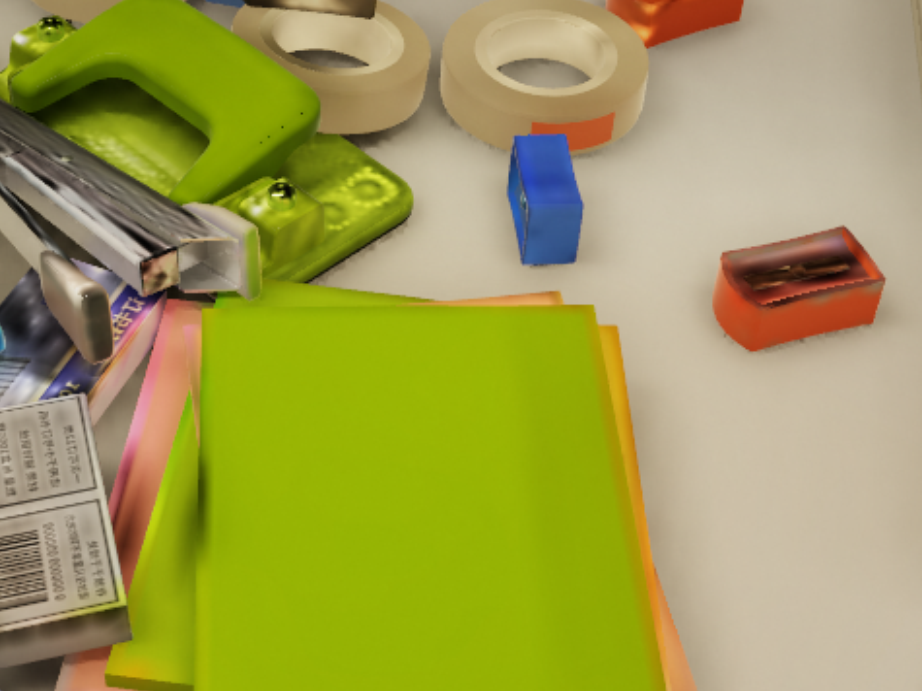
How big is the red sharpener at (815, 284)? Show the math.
Real size: about 3.7 cm
Endpoints: (712, 307), (881, 270)
Size in the image = sqrt((881 - 712)^2 + (307 - 270)^2) = 173 px
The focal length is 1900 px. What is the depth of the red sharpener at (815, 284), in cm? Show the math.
Distance = focal length * real size / size in the image = 1900 * 3.7 / 173 = 40.6 cm
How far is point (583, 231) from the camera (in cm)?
43.2
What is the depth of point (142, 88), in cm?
43.0
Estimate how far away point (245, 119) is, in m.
0.414
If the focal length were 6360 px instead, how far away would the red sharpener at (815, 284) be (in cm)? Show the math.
Distance = focal length * real size / size in the image = 6360 * 3.7 / 173 = 136.0 cm
